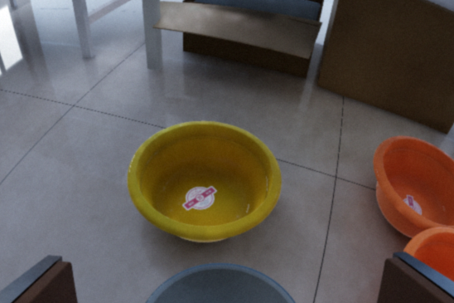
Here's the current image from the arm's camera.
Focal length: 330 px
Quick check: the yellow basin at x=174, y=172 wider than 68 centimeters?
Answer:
No
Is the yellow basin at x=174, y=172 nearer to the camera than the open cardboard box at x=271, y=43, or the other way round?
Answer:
The yellow basin
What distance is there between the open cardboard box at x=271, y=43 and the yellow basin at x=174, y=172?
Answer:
48.0 centimeters
